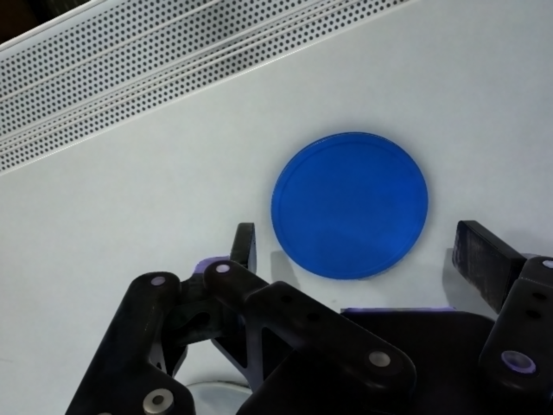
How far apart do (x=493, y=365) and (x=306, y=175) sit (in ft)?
0.391

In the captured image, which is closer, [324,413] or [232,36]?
[324,413]

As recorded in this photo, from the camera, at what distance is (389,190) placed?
0.175 metres

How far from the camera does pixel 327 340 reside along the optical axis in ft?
0.239

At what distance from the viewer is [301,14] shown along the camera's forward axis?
0.306 m

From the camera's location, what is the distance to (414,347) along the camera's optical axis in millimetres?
80

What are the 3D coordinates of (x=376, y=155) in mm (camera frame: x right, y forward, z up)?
(48, 169, 25)

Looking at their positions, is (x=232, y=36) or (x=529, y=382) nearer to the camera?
(x=529, y=382)

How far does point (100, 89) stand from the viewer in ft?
1.091

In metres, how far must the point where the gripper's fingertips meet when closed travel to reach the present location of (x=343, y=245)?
0.021

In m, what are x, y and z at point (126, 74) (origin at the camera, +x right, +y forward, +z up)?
(-0.138, 0.327, 0.122)

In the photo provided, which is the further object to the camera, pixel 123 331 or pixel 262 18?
pixel 262 18

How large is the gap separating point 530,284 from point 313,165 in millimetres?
102

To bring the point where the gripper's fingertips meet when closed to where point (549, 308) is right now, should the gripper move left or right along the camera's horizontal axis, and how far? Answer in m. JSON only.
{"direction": "right", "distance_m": 0.028}

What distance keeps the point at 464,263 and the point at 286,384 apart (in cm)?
10.8

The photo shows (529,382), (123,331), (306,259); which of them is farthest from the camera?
(306,259)

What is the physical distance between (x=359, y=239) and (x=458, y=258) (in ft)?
0.158

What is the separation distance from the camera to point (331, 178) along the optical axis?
0.174m

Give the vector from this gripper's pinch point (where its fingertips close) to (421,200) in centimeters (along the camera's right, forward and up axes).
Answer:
(3.8, 0.9, 1.4)

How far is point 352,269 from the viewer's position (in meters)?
0.191

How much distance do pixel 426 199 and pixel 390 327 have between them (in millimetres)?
106

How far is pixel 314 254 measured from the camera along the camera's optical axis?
0.189 metres

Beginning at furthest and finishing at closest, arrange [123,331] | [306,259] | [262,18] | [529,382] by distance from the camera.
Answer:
[262,18] → [306,259] → [123,331] → [529,382]

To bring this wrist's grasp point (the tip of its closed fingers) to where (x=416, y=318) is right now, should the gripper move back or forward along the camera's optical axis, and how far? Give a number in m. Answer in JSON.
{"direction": "back", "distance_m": 0.078}

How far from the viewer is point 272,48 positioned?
0.317 m

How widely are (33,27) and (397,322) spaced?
0.940 metres

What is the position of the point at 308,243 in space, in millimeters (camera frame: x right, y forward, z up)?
(17, 186, -19)
